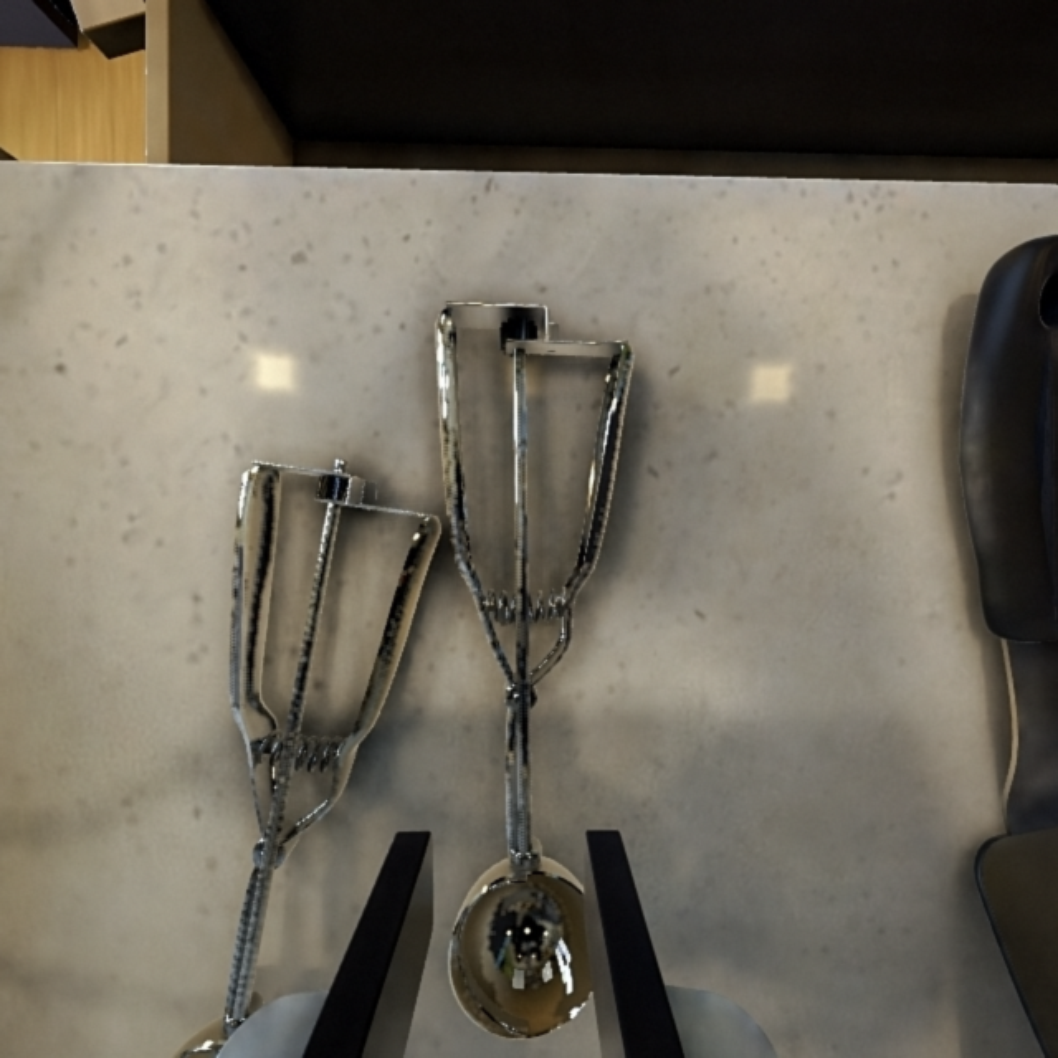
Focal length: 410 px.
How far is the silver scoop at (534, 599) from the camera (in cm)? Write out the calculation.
Actual span: about 21.4 cm
Opposite edges: (534, 304), (534, 1037)
Apparent span = 1037 - 304 = 733 px
Depth = focal length * actual span / apparent span = 410 * 21.4 / 733 = 12.0 cm
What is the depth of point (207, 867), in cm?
14.5
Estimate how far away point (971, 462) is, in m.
0.130
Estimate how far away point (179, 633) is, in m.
0.142
